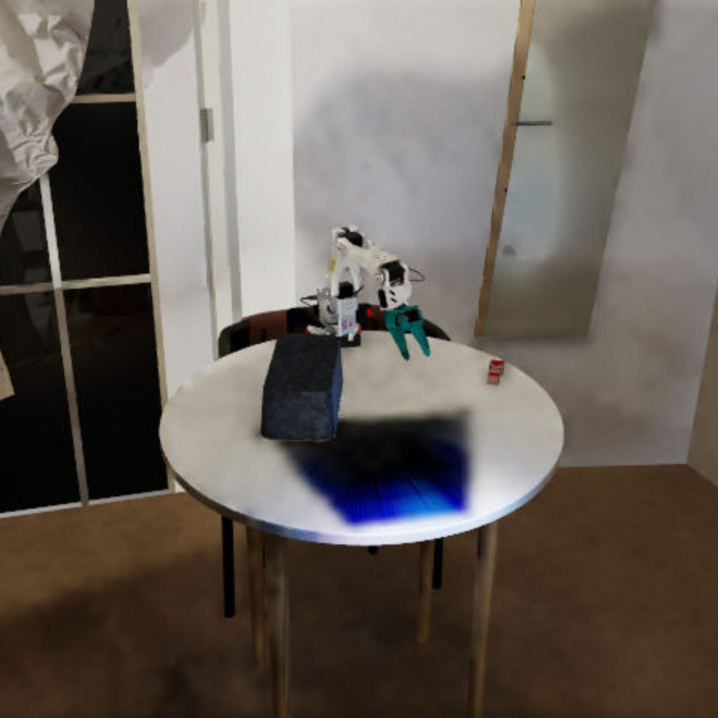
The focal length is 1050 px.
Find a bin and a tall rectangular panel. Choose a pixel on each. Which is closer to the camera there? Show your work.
Bin: pixel (296, 401), depth ≈ 181.7 cm
Tall rectangular panel: pixel (545, 210), depth ≈ 276.8 cm
Comparison: 181.7 < 276.8
Closer: bin
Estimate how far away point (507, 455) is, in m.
1.83
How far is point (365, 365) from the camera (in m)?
2.12
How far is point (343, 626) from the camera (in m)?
2.51
